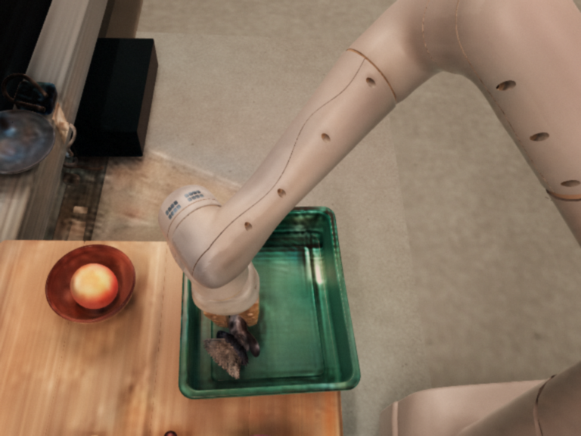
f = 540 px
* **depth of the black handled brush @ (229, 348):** 33.1 inches
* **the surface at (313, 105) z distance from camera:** 25.0 inches
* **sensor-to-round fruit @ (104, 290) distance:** 34.7 inches
